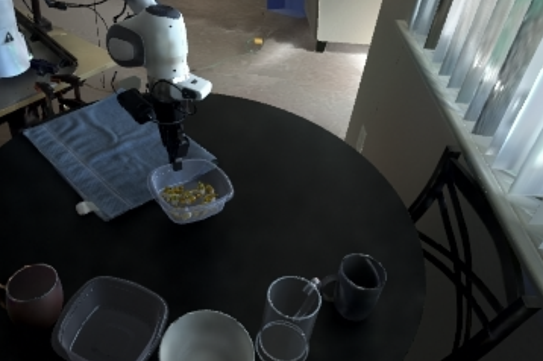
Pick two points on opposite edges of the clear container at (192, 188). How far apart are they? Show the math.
Actual span ≈ 17.3 cm
Opposite edges: (156, 201), (228, 177)
Span in the image = √((228 − 156)² + (201 − 177)²) = 76 px
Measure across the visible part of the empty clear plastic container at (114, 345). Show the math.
Actual span ≈ 17.9 cm
Opposite edges: (66, 304), (154, 348)
Span in the image = √((154 − 66)² + (348 − 304)²) = 98 px
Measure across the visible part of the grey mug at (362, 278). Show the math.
Actual span ≈ 11.9 cm
Opposite edges: (335, 306), (379, 263)
Span in the image = √((379 − 335)² + (306 − 263)²) = 62 px
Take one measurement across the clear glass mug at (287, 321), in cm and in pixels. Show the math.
Actual span ≈ 8.3 cm
Opposite edges: (262, 315), (312, 327)
Span in the image = √((312 − 262)² + (327 − 315)²) = 51 px
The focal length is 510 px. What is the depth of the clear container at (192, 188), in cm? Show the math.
Depth = focal length × actual span / span in the image = 510 × 17.3 / 76 = 116.1 cm
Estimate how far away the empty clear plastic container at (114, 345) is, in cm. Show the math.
Depth = focal length × actual span / span in the image = 510 × 17.9 / 98 = 93.2 cm
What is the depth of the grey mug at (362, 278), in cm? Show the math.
Depth = focal length × actual span / span in the image = 510 × 11.9 / 62 = 97.9 cm
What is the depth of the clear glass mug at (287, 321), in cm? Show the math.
Depth = focal length × actual span / span in the image = 510 × 8.3 / 51 = 83.0 cm
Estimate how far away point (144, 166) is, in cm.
128.5
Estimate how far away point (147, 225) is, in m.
1.145
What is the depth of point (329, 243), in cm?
114.7
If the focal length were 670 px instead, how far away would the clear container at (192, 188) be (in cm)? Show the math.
Depth = focal length × actual span / span in the image = 670 × 17.3 / 76 = 152.5 cm
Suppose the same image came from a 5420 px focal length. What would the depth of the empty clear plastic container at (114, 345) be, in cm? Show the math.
Depth = focal length × actual span / span in the image = 5420 × 17.9 / 98 = 990.0 cm
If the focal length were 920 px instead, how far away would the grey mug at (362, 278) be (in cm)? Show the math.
Depth = focal length × actual span / span in the image = 920 × 11.9 / 62 = 176.6 cm
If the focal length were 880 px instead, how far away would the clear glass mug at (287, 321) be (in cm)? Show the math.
Depth = focal length × actual span / span in the image = 880 × 8.3 / 51 = 143.2 cm
